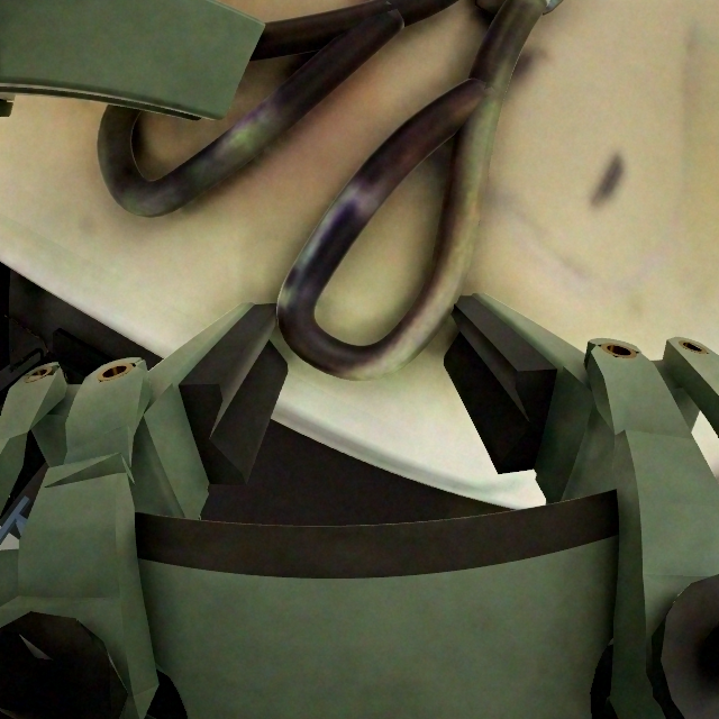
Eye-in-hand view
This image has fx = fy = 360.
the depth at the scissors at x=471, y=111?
68 mm.

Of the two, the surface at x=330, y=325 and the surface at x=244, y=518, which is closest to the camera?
The surface at x=330, y=325.

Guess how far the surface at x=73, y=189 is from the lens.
80 mm.

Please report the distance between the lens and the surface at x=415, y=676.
15 mm.

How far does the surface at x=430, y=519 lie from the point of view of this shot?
1345 mm.

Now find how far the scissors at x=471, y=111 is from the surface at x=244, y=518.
1539 mm.

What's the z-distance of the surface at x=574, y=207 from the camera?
87 mm.

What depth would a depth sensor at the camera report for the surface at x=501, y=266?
96 mm.

